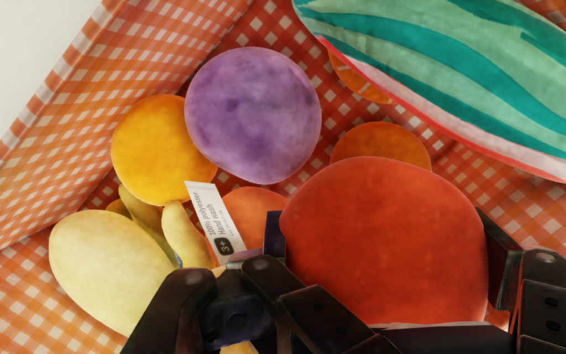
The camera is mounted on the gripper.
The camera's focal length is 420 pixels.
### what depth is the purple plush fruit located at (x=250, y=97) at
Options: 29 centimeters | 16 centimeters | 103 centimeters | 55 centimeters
16 centimeters

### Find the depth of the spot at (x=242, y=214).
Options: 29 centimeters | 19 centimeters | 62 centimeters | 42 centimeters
19 centimeters

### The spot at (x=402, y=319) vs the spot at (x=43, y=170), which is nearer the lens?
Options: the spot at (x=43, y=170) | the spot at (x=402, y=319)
the spot at (x=402, y=319)

